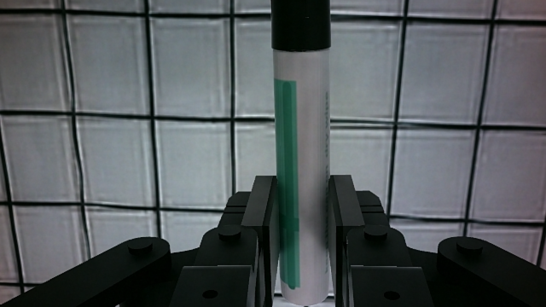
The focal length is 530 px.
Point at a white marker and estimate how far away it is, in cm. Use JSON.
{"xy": [299, 168], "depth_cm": 14.3}
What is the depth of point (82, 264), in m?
0.105
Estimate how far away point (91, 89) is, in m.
0.244
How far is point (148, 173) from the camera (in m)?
0.255
